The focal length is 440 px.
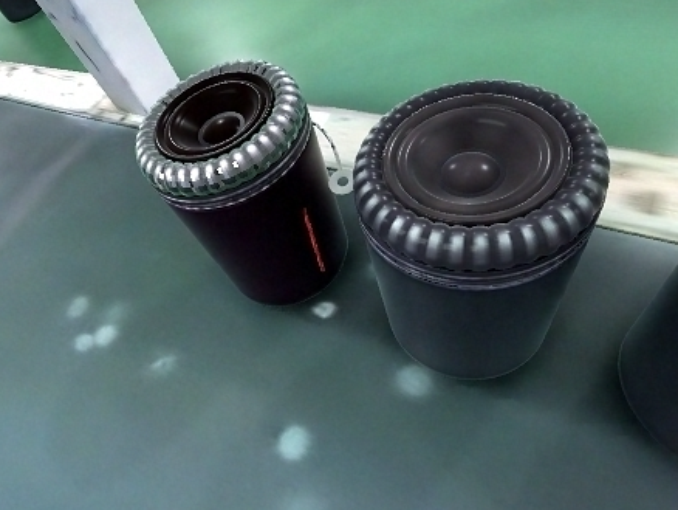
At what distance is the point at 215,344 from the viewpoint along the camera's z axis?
0.650ft

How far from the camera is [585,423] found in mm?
154

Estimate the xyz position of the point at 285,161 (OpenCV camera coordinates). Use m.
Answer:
(-0.017, -0.029, 0.139)

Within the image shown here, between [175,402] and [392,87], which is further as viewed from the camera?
[392,87]

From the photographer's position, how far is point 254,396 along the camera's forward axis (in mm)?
181

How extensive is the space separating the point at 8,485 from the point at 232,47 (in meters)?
0.35

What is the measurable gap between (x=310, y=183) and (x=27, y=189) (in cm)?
25.5

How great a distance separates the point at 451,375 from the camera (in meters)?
0.16

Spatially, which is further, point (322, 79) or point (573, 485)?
point (322, 79)

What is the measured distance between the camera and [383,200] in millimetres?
109

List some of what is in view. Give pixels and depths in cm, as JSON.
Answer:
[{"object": "black cylinder", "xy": [225, 144], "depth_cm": 13.6}]

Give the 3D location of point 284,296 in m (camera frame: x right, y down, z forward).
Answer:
(-0.025, 0.018, 0.190)

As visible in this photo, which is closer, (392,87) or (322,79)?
(392,87)

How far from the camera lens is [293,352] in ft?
0.62

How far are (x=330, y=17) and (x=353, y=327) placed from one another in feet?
0.98

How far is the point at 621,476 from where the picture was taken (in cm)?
14.4

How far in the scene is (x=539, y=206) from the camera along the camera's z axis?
0.329 ft
